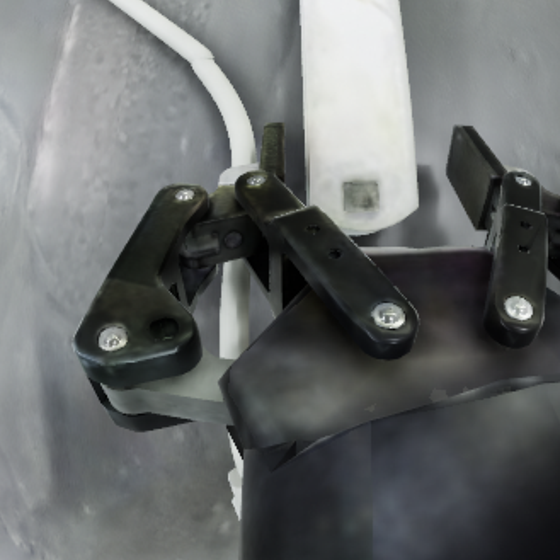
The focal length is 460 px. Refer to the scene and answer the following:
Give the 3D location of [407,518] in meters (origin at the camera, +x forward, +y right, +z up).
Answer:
(0.041, 0.012, -0.024)

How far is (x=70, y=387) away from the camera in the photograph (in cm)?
17.9

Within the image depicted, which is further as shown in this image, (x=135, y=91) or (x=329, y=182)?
(x=135, y=91)

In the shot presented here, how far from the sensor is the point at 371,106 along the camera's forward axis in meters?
0.156

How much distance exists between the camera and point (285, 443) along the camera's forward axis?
0.069 metres

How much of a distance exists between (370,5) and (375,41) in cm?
1.6

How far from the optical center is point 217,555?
0.583ft

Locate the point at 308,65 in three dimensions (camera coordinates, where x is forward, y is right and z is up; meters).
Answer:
(0.155, 0.011, 0.078)

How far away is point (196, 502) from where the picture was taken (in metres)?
0.178

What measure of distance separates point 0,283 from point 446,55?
227 millimetres

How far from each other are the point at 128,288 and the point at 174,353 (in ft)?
0.063

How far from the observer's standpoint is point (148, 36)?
183 millimetres

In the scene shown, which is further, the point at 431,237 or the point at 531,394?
the point at 431,237

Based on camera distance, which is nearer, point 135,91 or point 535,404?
point 535,404

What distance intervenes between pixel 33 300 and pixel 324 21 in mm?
167

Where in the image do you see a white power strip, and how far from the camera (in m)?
[354, 102], 0.156 m

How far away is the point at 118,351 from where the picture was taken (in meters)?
0.079

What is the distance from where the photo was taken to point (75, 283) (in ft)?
0.591
